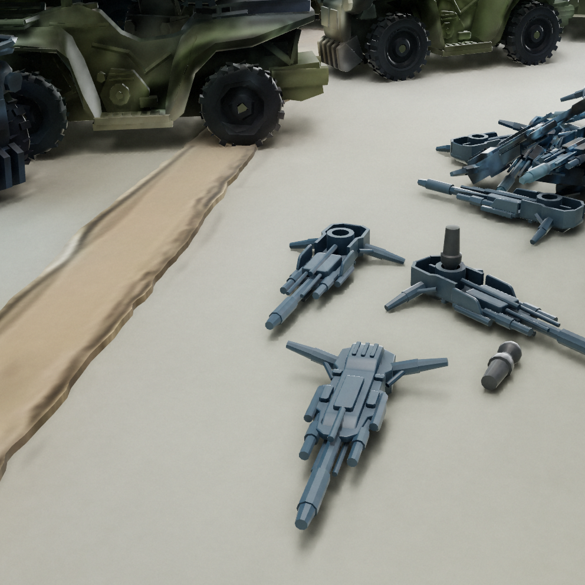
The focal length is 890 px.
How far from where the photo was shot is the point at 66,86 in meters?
0.481

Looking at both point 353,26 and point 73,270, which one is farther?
point 353,26

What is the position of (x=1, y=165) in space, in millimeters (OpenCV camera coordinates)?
(-130, -57, 403)

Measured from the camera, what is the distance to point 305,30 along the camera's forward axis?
80.8 centimetres

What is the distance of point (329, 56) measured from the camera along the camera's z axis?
0.638 m

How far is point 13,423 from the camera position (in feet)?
0.796

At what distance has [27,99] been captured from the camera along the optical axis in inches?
18.11

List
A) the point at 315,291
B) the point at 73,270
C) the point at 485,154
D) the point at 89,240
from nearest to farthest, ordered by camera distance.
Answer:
the point at 315,291, the point at 73,270, the point at 89,240, the point at 485,154

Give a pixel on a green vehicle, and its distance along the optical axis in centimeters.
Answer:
(527, 19), 64.5 centimeters

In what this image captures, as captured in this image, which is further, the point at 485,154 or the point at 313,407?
the point at 485,154

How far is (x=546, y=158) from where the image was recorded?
1.192ft

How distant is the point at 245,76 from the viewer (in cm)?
46.2

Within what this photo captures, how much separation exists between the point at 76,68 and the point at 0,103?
78mm

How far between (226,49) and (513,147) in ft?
0.528

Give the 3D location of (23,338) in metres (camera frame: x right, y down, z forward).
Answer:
(-0.086, 0.015, 0.287)

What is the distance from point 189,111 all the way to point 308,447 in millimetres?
313

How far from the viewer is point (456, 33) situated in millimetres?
654

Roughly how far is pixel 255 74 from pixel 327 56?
0.648 ft
